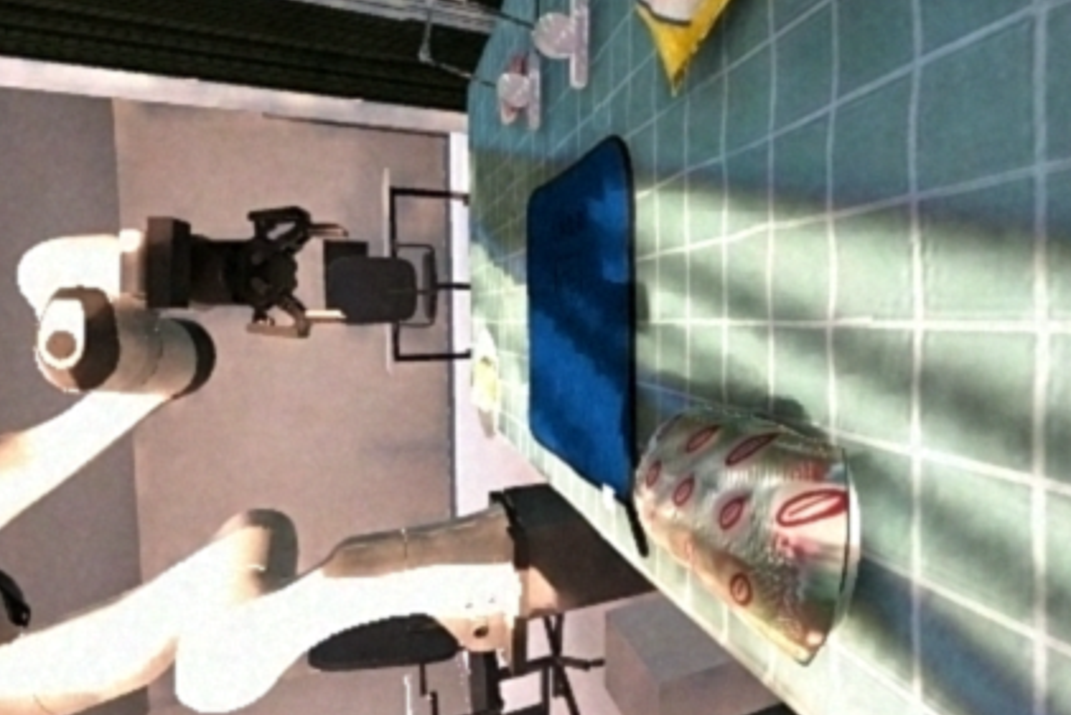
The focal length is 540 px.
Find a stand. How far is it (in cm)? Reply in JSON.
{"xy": [553, 41], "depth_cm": 47.0}
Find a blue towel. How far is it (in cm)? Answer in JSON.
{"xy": [578, 217], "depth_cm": 50.1}
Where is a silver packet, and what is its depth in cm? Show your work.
Position in the image: (703, 512)
Opposite edges: (664, 424), (854, 587)
Apparent span = √((854 - 664)² + (587 - 424)²) = 250 px
Real span ≈ 12.8 cm
Distance from the camera = focal length × real span / apparent span = 540 × 12.8 / 250 = 27.6 cm
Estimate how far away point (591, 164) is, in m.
0.465
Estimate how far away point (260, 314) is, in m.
0.605
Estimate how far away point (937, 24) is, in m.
0.189
